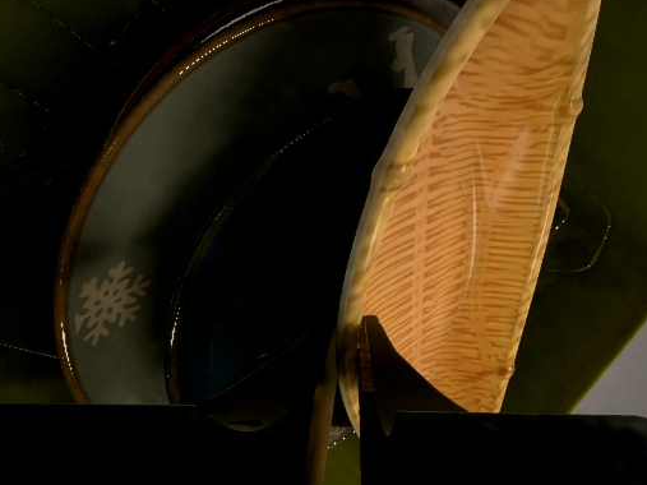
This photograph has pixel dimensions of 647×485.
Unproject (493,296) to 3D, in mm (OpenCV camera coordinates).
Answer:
(81, 26, 191)

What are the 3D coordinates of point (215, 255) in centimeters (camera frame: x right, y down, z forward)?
(-3.5, 0.5, 14.6)

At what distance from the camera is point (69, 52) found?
0.19 m

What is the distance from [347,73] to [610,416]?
151 mm

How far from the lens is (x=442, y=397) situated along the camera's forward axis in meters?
0.08

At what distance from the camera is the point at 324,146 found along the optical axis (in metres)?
0.15

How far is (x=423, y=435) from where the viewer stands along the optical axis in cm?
2.9

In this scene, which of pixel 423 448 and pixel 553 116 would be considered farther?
pixel 553 116

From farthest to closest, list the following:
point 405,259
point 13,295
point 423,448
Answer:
point 13,295
point 405,259
point 423,448

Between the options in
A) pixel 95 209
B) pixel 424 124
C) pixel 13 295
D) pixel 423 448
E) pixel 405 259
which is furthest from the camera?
pixel 13 295

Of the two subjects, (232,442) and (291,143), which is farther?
(291,143)

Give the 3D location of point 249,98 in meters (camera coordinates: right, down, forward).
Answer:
(-0.023, -0.047, 0.144)

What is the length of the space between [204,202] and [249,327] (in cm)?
5.6

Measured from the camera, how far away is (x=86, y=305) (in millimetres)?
137

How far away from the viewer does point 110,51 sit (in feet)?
0.63

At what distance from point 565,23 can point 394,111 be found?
0.06 meters

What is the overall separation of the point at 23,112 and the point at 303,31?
127 millimetres

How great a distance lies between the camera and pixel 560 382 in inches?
10.82

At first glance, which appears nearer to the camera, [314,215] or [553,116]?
[553,116]

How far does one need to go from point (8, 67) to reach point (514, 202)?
20.5 centimetres

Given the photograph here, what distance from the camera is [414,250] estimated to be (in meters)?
0.16

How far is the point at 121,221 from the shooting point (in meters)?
0.14

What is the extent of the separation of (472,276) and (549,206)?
4.7cm
